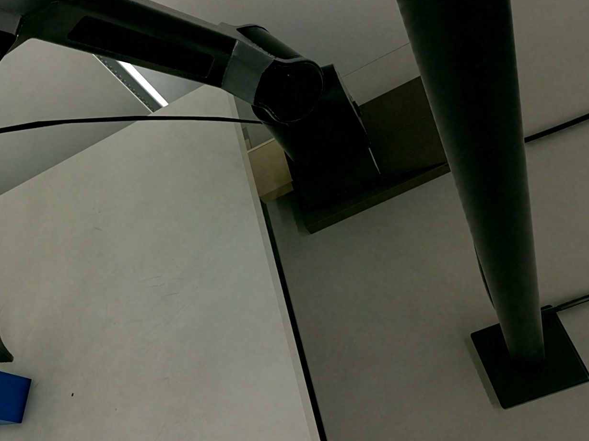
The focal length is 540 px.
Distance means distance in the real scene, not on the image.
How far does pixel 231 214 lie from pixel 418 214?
0.702 feet

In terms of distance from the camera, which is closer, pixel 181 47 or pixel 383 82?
pixel 181 47

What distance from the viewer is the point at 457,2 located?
12.7 cm

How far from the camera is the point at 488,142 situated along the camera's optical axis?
17.5cm

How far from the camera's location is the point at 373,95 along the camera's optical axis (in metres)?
0.678

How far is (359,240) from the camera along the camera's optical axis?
0.592 metres

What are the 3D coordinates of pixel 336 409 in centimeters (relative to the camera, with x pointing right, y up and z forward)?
(4.1, -18.4, 51.9)

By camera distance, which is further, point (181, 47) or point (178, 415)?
point (178, 415)

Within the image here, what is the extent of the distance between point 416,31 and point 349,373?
0.439 metres

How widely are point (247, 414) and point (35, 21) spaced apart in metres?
0.375

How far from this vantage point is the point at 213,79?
1.481ft

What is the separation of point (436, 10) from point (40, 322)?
2.230 feet

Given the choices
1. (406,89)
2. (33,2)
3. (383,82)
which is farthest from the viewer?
(383,82)

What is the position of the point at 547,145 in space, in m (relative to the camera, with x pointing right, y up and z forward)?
(0.262, 0.078, 0.553)

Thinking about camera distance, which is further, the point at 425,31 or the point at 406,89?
the point at 406,89

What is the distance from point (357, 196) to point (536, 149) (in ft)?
0.634

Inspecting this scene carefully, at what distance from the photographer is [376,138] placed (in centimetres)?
62.3

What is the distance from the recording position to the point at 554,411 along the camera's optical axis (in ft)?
1.460

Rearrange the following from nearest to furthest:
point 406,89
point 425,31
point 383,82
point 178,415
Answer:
1. point 425,31
2. point 178,415
3. point 406,89
4. point 383,82

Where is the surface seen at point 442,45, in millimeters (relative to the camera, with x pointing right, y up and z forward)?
(39, 46, 140)

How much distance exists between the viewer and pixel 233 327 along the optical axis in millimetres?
561

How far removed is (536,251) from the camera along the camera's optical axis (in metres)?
0.509

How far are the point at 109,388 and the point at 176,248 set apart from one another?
0.172 meters
